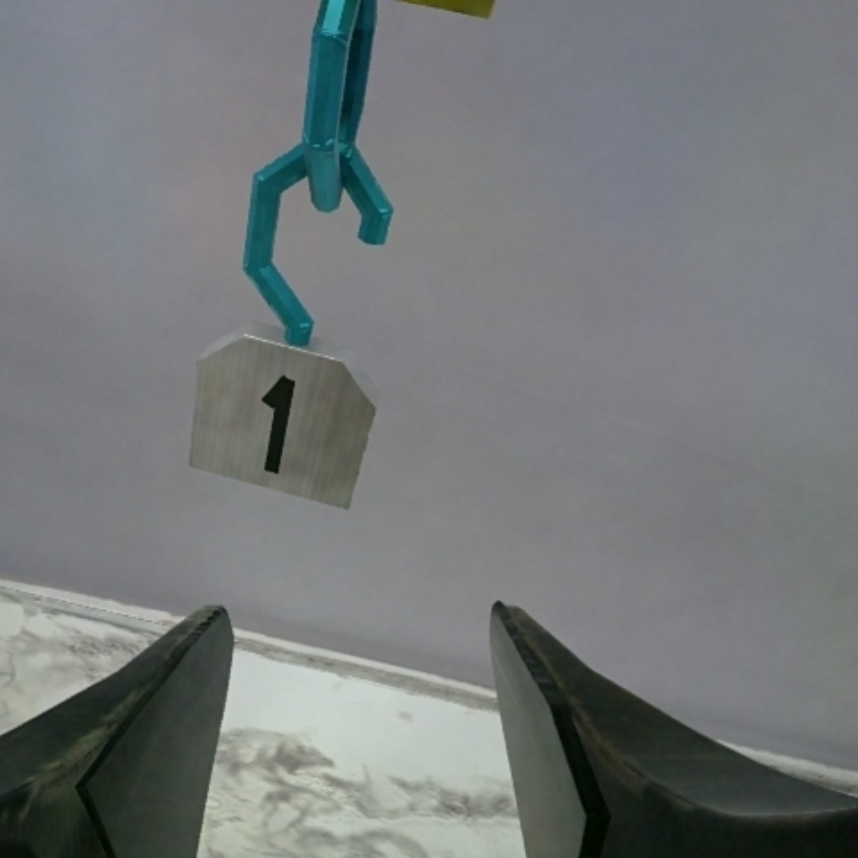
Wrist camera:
Figure out whether the tag lies left or right of the hand.
1: right 2: left
Answer: 2
How distant is the triple pulley block from the gripper fingertips?
1: 5.9 centimetres 2: 8.9 centimetres 3: 13.5 centimetres
Answer: 2
Is the surface at (424,705) to the gripper's left or to its right?
1: right 2: left
Answer: 1
From the tips of the fingers, how far is it to the surface at (258,853)?
1: 152.2 centimetres 2: 76.6 centimetres 3: 38.5 centimetres 4: 19.4 centimetres
Answer: 3
How far is it, along the gripper's heading, from the fingertips to the tag?
1: 3.3 centimetres 2: 2.0 centimetres
Answer: 2
Which way should I jog the tool to line it up with the surface at (285,708), left or right?
1: right 2: left
Answer: 2
What's the along-axis gap between the gripper tips and the surface at (285,708)?
1: 9.4 centimetres 2: 16.3 centimetres 3: 5.4 centimetres
Answer: 2
